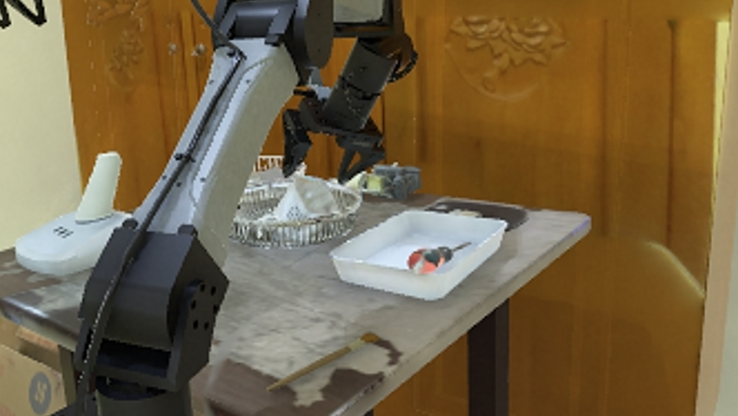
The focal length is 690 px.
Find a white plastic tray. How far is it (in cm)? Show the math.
Position in the image: (365, 256)
Endpoints: (340, 245), (484, 262)
Size in pixels = √((484 − 340)² + (262 − 245)²) = 145 px
Actual size ≈ 17.2 cm
Depth = focal length × actual size ÷ size in pixels = 690 × 17.2 ÷ 145 = 81.8 cm
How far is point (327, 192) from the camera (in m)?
0.941
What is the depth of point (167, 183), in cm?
48.6
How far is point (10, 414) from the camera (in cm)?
150.8
